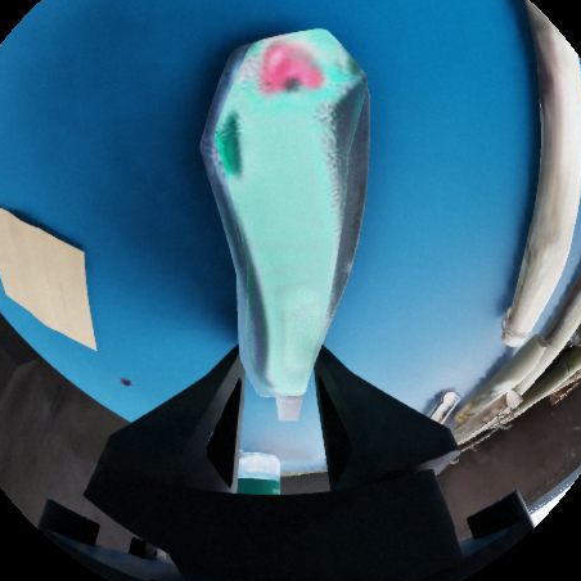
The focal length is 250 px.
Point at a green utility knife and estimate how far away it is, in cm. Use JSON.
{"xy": [275, 153], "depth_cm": 5.3}
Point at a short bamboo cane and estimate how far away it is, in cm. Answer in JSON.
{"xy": [500, 382], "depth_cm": 14.3}
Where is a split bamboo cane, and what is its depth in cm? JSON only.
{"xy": [449, 396], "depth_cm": 16.9}
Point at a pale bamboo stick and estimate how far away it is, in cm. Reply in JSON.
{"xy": [548, 250], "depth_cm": 6.8}
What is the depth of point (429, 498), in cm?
2.4
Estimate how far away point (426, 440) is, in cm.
3.7
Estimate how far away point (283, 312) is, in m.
0.078
